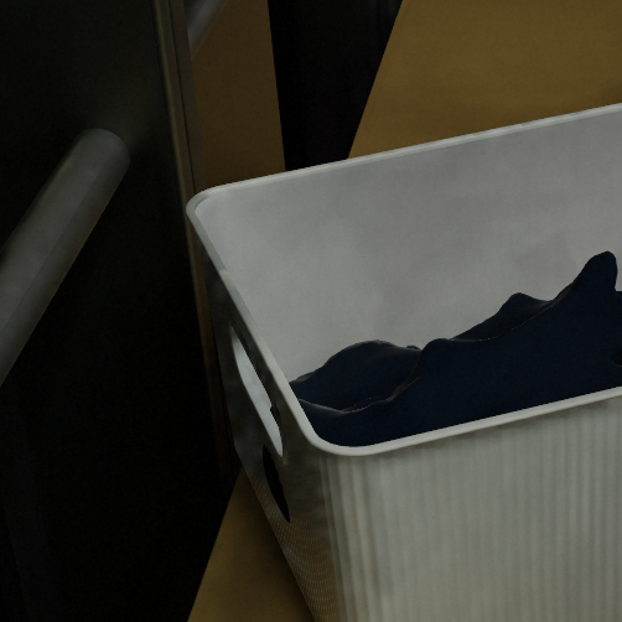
How far away from the viewer does the spot at (312, 496) sit, in metres? -> 0.837 meters
Depth reading at the spot at (165, 473), in metres? -> 1.178 meters
The spot at (353, 438) or the spot at (612, 236), which one's closer? -> the spot at (353, 438)
Please compare the spot at (351, 39) and the spot at (50, 606) and say which is nearer to the camera. -> the spot at (50, 606)
What's the depth to the spot at (511, 389), in metres? -> 0.910 meters
What is the direct line distance between the spot at (50, 606) and the spot at (612, 236), in metres? -> 0.478 meters
